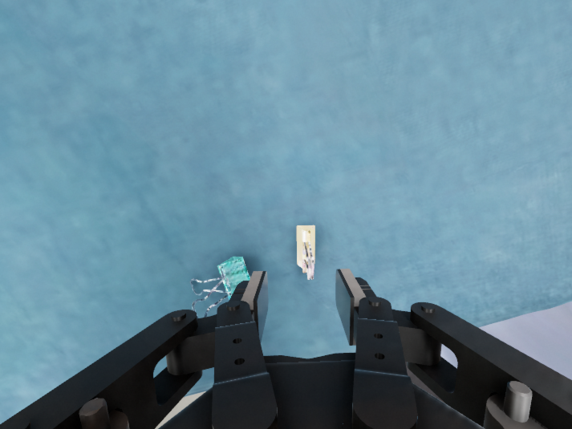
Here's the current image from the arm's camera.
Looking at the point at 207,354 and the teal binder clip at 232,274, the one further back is the teal binder clip at 232,274.
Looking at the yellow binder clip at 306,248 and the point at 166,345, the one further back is the yellow binder clip at 306,248.
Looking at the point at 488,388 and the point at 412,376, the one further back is the point at 412,376.
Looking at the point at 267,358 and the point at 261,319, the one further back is the point at 261,319.
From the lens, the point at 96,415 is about 6.6 centimeters away.
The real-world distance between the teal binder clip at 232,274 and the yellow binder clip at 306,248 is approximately 6.4 centimeters.
